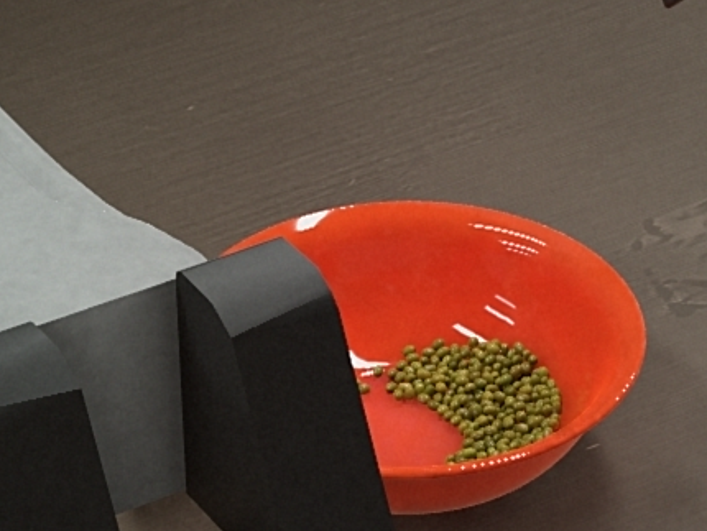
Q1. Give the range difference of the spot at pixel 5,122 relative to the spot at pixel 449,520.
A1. -2.0 feet

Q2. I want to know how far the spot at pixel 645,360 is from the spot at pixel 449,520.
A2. 0.4 feet

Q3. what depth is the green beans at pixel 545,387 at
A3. 5.2 feet

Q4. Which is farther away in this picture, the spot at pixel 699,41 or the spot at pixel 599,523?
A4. The spot at pixel 699,41

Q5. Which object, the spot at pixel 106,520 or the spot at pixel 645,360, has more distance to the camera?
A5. The spot at pixel 645,360

